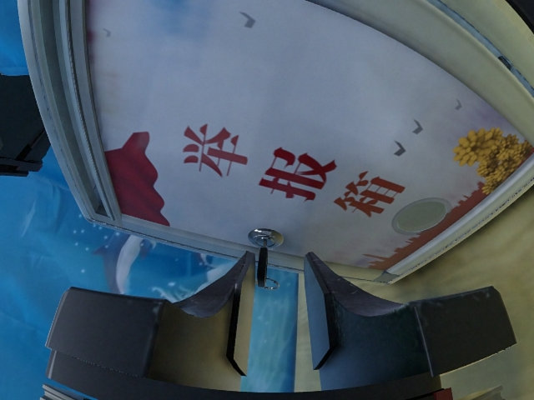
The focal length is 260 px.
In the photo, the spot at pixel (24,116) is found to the left of the gripper.
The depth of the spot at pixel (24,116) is 113mm.
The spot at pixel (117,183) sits 101mm from the gripper's fingertips.
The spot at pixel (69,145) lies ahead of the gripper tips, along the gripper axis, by 16mm.
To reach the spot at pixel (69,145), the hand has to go left.
